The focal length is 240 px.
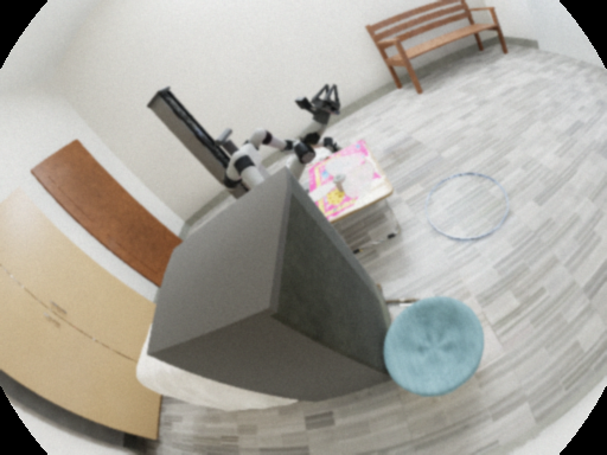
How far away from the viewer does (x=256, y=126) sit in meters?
2.52

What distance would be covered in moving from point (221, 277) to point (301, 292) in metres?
0.14

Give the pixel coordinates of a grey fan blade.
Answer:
(347, 178)

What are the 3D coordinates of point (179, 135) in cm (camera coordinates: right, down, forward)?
(-66.4, -49.3, 107.8)

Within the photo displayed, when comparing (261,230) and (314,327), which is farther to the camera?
(261,230)

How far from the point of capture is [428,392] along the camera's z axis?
411 mm

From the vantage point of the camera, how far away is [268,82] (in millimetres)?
2221

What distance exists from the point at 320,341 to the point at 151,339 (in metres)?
0.34

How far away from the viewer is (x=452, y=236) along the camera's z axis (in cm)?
90.4

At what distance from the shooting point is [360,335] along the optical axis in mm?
470

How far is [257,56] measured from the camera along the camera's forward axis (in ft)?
6.62

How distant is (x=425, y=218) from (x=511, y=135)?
0.87 meters

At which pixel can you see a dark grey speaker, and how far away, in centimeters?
(300, 332), 30.7 centimeters

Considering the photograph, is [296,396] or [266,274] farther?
[296,396]

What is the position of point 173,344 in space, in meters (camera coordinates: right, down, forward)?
(-0.217, 0.195, 0.318)

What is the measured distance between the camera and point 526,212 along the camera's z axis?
0.71 meters

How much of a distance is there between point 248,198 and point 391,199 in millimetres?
1009

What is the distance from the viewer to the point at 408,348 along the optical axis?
1.811 ft

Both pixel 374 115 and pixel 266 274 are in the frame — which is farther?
pixel 374 115
